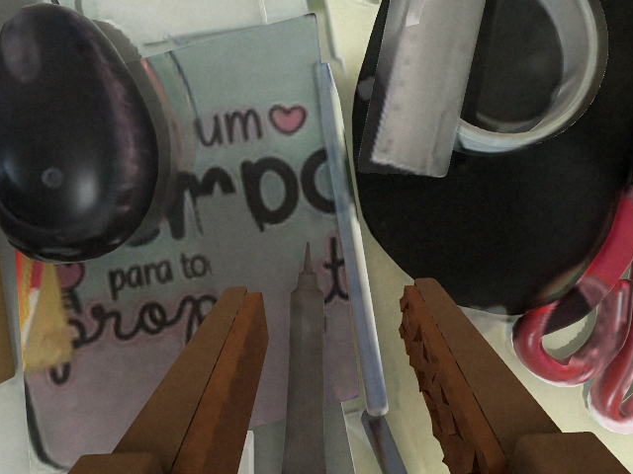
> How far off is the long blue-grey stick seen at (353, 261) from whoever took this picture in centimeters?
14.3 cm
> In this image, is the tape roll seen at (570, 103) over 20 cm away from the camera?
no
> How far back from the lens is the pointed cylinder seen at (304, 377) in centimeters?
13.8 cm
> Estimate the camera's range to the silver ruler seen at (405, 68). In centimeters, please.
12.9 cm
> I want to know how far the pointed cylinder seen at (304, 377) is from the tape roll seen at (570, 103). In centimeters, please.
16.8 cm
> What distance separates the point at (588, 22) from the camera in centimeters?
13.3 cm
> I want to know how far the point at (275, 107) is from the camera. In centimeters, please.
14.8 cm
> Would you say the point at (382, 269) lies more than 21 cm from where the camera is?
no
